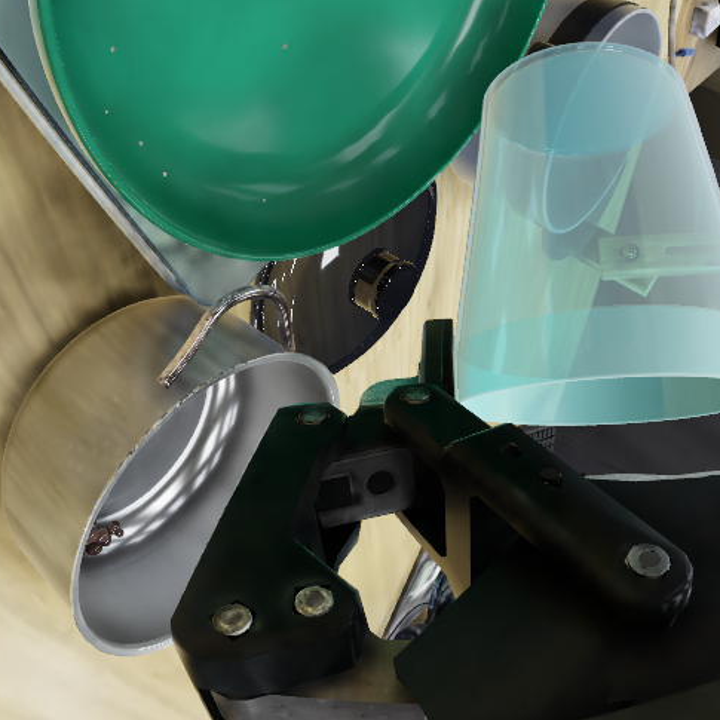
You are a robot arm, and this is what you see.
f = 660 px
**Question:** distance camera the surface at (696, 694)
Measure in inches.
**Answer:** Roughly 1.5 in.

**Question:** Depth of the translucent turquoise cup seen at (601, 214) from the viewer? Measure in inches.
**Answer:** The camera is 4.7 in from the translucent turquoise cup seen at (601, 214).

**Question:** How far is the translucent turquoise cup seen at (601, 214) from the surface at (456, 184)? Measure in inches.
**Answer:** That's roughly 9.0 in.

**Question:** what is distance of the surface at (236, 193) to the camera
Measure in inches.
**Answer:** Somewhere near 7.0 in.

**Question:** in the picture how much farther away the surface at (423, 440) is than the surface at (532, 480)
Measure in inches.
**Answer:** That's about 0.8 in.

